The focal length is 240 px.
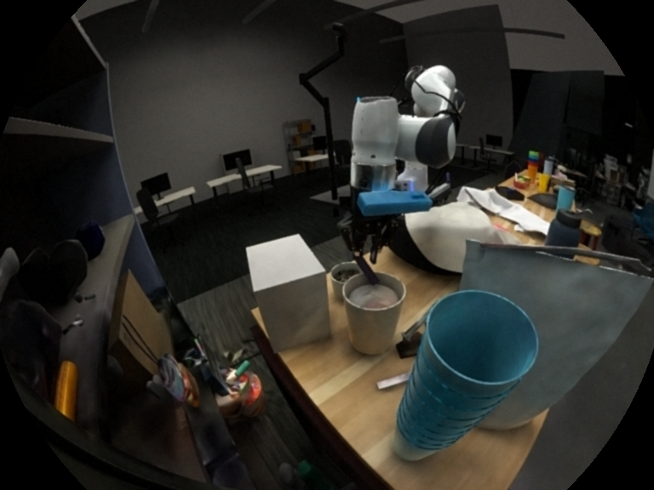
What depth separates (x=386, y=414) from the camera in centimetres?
27.6

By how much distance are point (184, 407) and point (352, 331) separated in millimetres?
570

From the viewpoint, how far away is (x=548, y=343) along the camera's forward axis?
0.145 meters

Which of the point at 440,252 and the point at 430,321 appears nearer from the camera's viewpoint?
the point at 430,321

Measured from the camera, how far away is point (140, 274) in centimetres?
85.0

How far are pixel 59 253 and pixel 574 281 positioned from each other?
0.901 metres

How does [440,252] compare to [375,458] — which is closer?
[375,458]

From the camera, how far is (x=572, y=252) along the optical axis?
0.121 m

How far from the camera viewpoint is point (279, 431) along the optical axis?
3.352 ft

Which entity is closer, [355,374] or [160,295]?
[355,374]

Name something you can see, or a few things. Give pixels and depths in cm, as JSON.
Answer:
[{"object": "white carton", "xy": [288, 315], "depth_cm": 37.1}, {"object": "white linen", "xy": [523, 217], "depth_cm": 76.9}, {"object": "beige cup", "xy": [367, 324], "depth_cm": 33.4}, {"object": "blue cup", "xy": [481, 327], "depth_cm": 15.0}, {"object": "dark water bottle", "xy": [566, 219], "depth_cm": 32.5}]

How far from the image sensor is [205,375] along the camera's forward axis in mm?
811

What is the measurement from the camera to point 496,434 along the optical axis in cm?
19.7

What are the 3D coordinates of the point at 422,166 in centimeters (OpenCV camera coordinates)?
(43.9, -36.1, 98.2)

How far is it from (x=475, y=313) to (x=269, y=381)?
5.048ft

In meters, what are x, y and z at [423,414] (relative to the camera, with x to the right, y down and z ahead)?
(0.069, 0.122, 0.129)

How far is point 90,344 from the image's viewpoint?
0.246m

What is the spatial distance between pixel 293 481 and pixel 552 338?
1041mm
